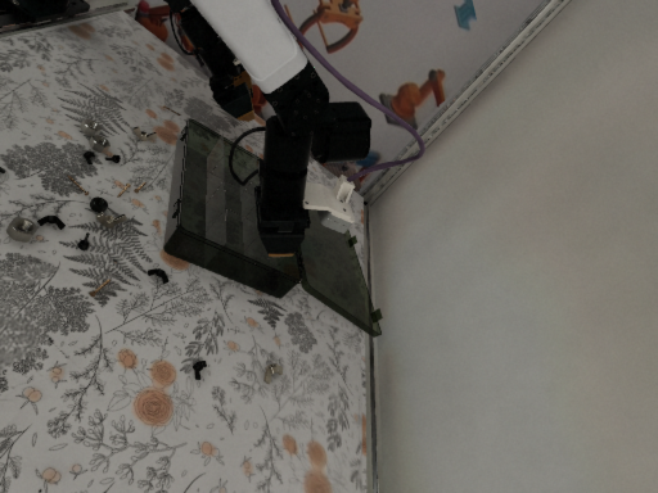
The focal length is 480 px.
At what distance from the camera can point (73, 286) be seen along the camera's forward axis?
49.5 cm

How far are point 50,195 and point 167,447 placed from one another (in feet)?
1.05

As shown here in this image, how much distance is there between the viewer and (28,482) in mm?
355

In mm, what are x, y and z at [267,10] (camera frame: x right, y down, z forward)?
(-55, -212, 431)

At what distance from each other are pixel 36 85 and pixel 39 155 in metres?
0.16

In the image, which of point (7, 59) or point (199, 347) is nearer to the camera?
point (199, 347)

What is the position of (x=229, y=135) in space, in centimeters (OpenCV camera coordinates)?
(-20.4, -22.7, 98.2)

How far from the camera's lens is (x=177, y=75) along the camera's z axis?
101.7cm

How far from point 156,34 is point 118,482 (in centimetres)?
106.8

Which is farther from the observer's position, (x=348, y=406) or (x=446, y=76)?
(x=446, y=76)

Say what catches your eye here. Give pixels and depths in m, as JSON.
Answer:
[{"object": "silver nut", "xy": [19, 234], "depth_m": 0.481}]

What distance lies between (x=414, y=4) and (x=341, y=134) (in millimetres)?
687

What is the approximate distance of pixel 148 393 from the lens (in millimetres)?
468

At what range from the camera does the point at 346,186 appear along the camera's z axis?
65.6 cm

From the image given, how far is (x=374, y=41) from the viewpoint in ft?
3.73

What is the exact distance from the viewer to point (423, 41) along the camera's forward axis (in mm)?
1131

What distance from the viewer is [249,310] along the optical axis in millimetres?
653

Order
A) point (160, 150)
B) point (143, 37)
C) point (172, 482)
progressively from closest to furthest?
point (172, 482) < point (160, 150) < point (143, 37)
